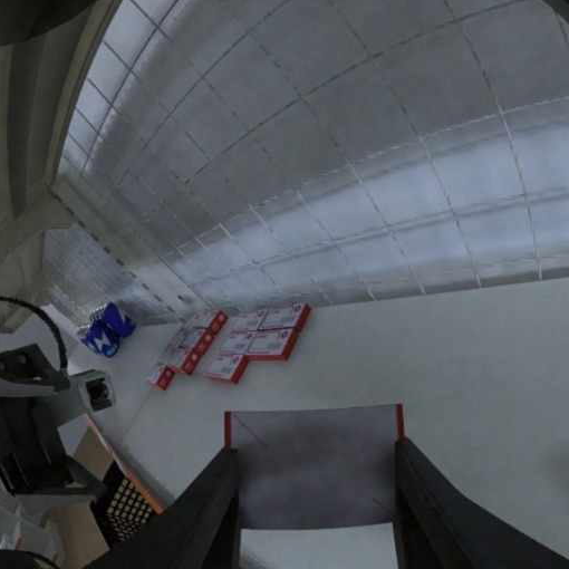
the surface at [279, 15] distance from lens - 0.20 m
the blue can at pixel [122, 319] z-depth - 0.86 m
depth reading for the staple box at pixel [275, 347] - 0.36 m
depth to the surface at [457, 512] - 0.05 m
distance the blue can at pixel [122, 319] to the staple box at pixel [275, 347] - 0.69 m
